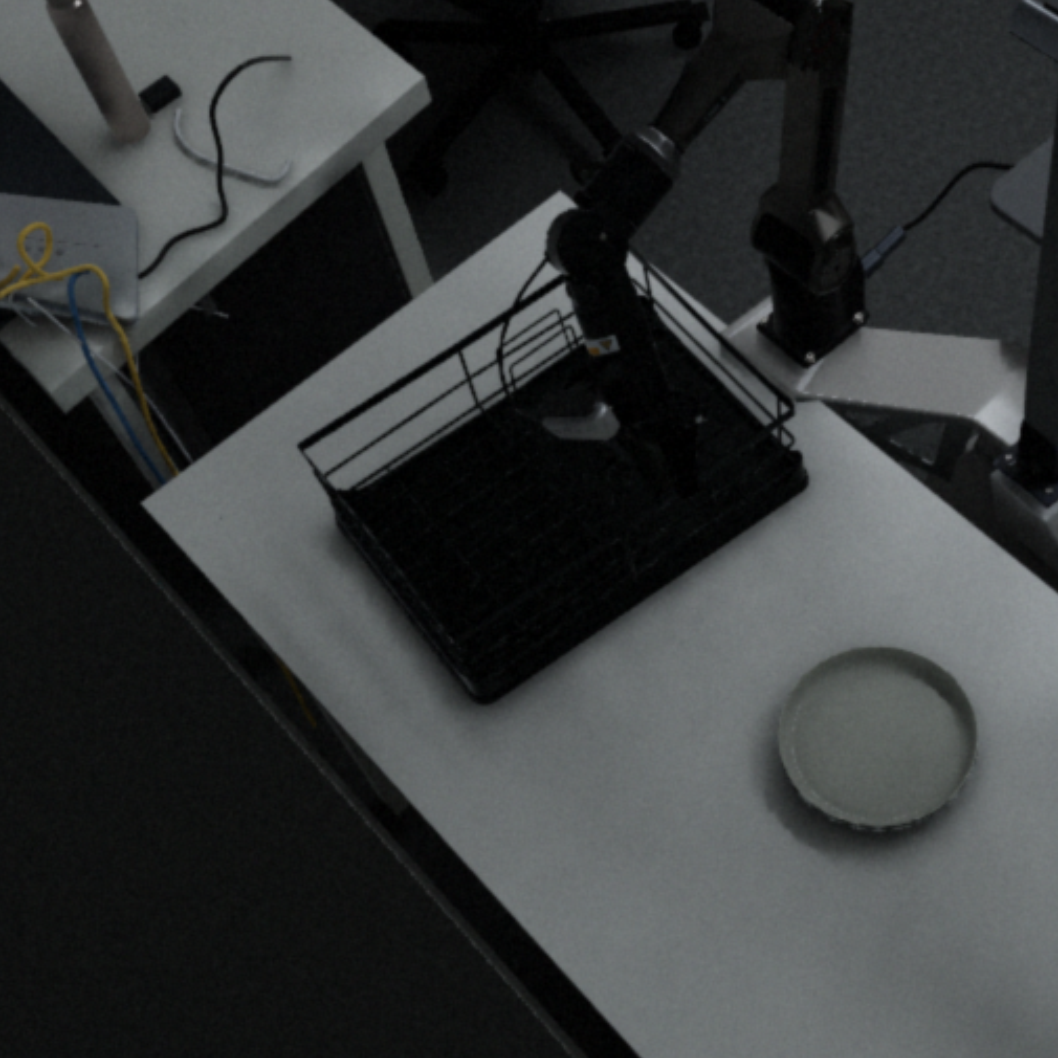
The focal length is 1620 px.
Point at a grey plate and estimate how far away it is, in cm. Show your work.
Location: (901, 723)
Edge pixels: (777, 736), (978, 736)
Size in pixels = 978 - 777 = 201 px
Real size ≈ 18.5 cm
Depth = focal length × real size / size in pixels = 1620 × 18.5 / 201 = 149.1 cm
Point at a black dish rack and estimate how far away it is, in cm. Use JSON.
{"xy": [378, 399], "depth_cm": 161.9}
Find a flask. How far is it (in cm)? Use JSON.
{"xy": [101, 86], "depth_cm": 190.2}
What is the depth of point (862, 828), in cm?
146.8
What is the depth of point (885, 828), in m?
1.465
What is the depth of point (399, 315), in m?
1.820
